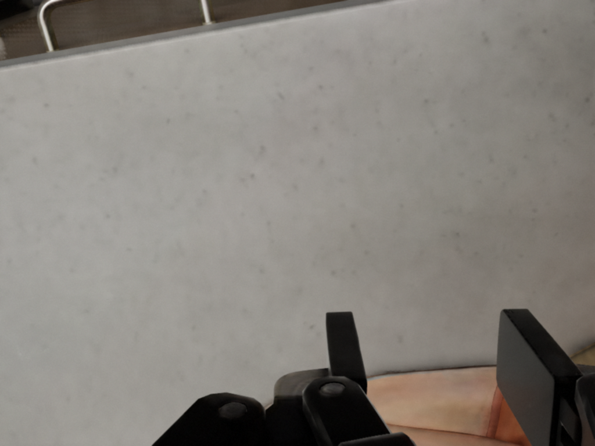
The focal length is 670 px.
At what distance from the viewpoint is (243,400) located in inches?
4.85

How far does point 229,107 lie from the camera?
0.324 metres

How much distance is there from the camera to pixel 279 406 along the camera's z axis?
0.430 feet

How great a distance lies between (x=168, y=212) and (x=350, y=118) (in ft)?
0.345

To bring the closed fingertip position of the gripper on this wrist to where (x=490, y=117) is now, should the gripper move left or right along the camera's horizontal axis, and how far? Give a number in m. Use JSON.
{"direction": "right", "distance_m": 0.060}

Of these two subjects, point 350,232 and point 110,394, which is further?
point 110,394

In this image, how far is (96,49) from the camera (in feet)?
1.053

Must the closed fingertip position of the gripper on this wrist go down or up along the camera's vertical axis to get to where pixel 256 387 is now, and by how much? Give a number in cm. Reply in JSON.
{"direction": "down", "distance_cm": 6.4}

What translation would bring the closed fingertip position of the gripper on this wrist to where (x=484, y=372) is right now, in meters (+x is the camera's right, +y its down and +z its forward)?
(0.073, 0.053, 0.205)

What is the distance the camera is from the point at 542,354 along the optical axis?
0.144 metres

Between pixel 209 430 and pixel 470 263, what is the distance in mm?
264

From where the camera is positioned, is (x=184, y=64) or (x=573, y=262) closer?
(x=184, y=64)

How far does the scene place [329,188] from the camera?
13.38 inches

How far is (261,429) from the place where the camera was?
0.387 ft

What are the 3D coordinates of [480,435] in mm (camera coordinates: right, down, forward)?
(108, 125, 397)

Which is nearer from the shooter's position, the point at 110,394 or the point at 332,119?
the point at 332,119

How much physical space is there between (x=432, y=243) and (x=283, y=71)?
118 mm

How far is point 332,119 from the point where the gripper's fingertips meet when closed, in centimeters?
17.2

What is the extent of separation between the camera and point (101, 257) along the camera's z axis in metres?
0.360

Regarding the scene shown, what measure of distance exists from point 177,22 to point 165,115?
0.464ft

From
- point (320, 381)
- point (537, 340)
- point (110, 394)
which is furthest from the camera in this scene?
point (110, 394)

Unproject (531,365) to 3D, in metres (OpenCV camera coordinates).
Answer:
(0.051, 0.031, 0.147)

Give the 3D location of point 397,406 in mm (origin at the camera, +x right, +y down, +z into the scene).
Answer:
(58, 106, 390)

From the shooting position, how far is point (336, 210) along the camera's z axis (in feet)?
1.132

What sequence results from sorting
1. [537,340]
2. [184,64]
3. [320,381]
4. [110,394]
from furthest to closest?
[110,394] > [184,64] > [537,340] > [320,381]

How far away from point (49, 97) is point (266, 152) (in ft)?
0.351

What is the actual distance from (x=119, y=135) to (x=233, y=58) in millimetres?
69
